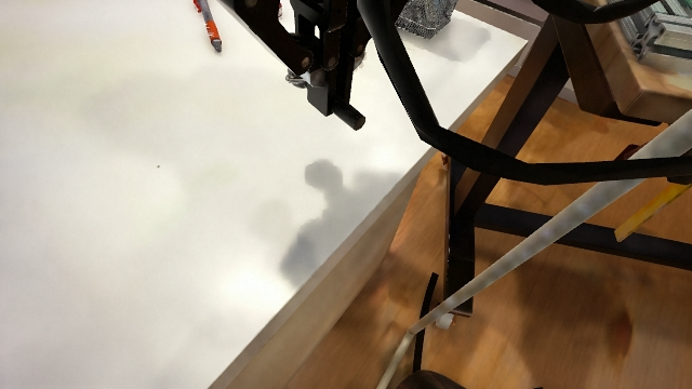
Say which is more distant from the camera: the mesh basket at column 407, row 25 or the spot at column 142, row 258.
mesh basket at column 407, row 25
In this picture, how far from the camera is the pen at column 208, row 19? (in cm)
41.2
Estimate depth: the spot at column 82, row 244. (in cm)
24.8
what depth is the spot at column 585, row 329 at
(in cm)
100.3
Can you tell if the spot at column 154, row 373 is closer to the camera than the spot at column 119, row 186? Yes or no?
Yes
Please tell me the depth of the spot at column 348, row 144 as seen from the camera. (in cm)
32.9
